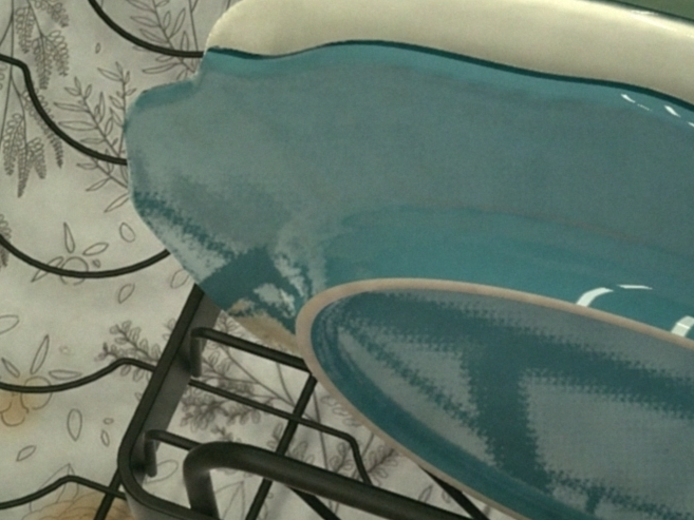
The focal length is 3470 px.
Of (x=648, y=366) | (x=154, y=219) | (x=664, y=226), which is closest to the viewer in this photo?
(x=664, y=226)

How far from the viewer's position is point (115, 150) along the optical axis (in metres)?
0.956

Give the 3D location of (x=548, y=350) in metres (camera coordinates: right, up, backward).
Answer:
(0.032, -0.015, -0.558)

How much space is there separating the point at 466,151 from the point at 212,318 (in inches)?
6.24

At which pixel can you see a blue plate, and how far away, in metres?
(507, 315), 0.550 metres

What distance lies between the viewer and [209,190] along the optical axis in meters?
0.579

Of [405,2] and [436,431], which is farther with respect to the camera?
[436,431]

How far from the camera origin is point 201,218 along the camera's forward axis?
1.952ft

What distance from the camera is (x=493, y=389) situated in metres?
0.587

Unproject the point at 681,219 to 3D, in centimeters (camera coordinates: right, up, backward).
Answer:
(4.9, 0.6, -50.8)

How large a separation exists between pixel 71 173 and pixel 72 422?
0.074 metres

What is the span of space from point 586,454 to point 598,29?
0.111m

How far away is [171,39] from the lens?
3.179 ft

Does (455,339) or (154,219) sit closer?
(455,339)

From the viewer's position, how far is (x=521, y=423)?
599 mm

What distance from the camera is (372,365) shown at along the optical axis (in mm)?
600

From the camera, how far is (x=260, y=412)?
3.010 feet

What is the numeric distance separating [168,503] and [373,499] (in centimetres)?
5.0
